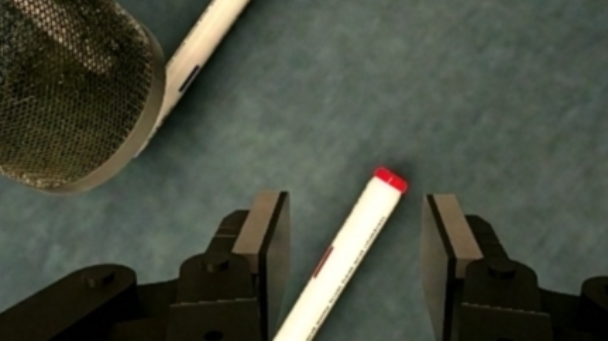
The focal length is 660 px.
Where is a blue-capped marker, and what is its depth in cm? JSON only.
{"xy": [195, 44], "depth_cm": 32.1}
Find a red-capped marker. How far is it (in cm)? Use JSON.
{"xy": [295, 327], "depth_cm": 28.6}
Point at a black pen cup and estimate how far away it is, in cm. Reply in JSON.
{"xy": [106, 135], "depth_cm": 24.1}
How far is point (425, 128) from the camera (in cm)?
29.7
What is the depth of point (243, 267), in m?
0.114
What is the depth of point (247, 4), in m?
0.333
